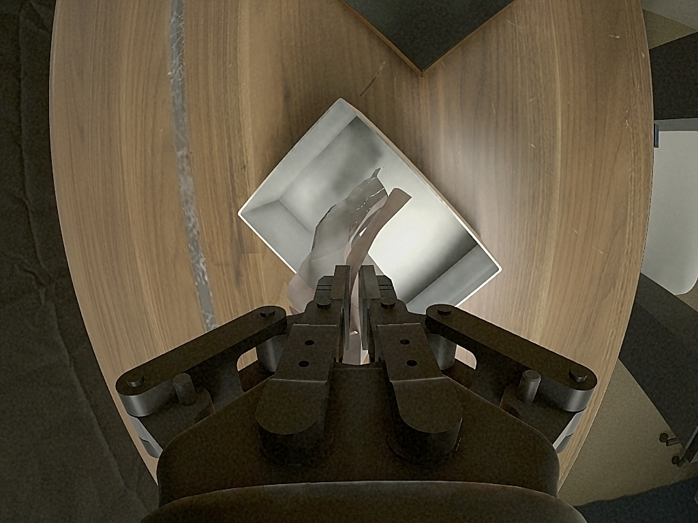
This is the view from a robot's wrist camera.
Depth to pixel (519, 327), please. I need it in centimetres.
around 31.3 centimetres
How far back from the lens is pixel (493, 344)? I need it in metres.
around 0.091 metres
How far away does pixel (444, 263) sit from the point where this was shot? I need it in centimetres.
around 30.6 centimetres
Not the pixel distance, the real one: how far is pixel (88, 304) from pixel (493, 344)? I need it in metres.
around 0.547 metres
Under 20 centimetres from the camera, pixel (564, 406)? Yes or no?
yes
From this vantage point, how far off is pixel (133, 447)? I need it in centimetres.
around 51.6 centimetres
